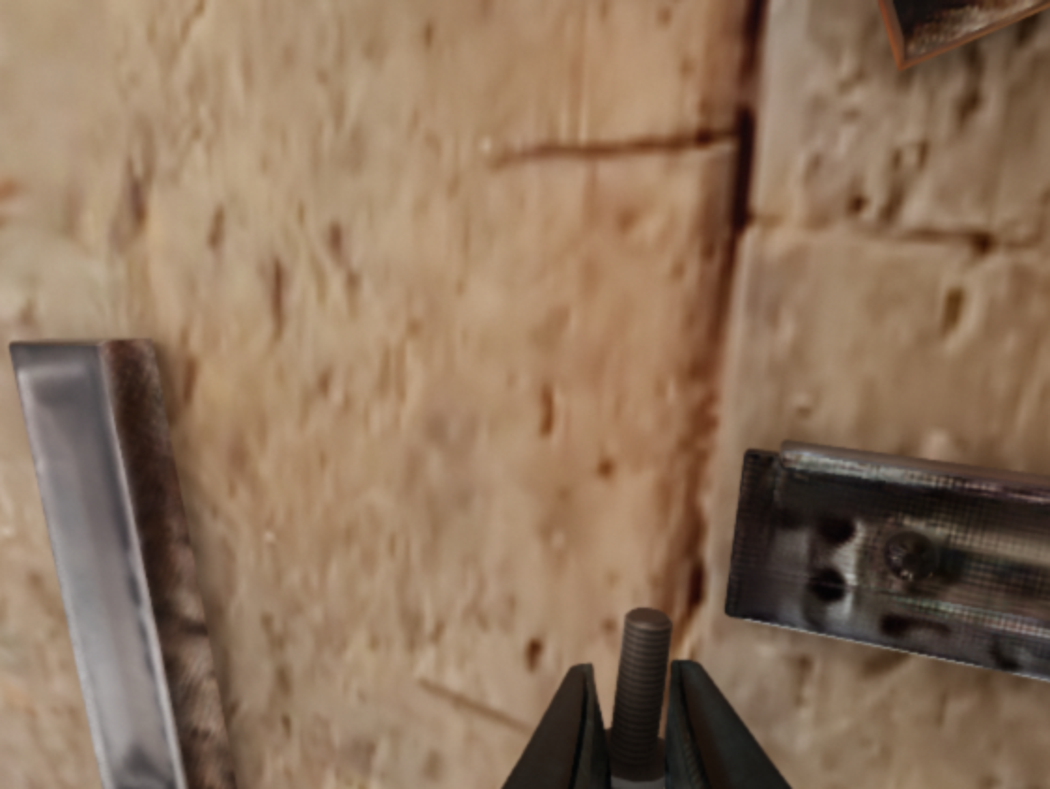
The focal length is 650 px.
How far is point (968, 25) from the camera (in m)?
0.088
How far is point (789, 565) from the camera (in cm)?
11.0
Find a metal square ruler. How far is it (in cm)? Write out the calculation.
Position in the image: (133, 707)
Opposite edges: (60, 586), (194, 561)
Size in pixels = sqrt((194 - 60)^2 + (586 - 561)^2) = 136 px
Real size: about 3.3 cm
Depth = focal length * real size / size in pixels = 650 * 3.3 / 136 = 15.8 cm
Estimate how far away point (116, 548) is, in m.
0.140
